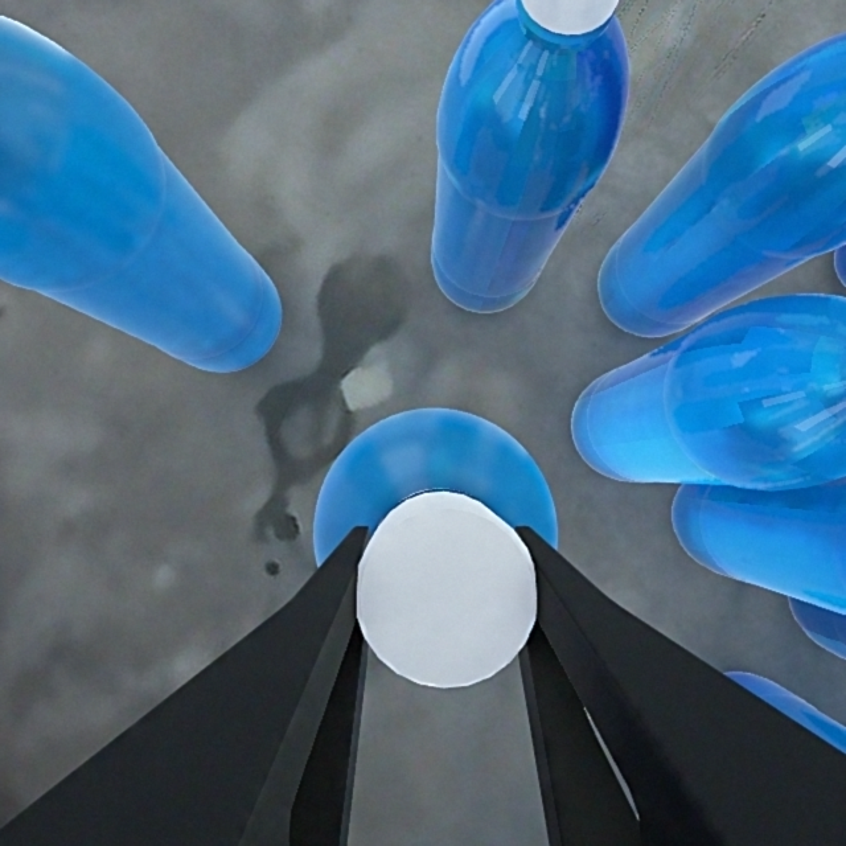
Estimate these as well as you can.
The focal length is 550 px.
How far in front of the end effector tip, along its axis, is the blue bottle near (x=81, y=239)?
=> ~9.4 cm.
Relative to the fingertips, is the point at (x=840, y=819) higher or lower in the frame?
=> Lower.
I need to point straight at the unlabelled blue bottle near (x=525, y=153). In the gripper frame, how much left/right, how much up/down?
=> Right: 3.5 cm, up: 6.6 cm.
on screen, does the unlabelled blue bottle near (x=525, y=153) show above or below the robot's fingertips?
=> Above.
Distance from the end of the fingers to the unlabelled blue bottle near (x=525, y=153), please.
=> ~15.6 cm.
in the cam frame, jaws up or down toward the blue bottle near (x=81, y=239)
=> Up.
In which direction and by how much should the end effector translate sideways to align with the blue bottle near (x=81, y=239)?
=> Left: 11.2 cm.
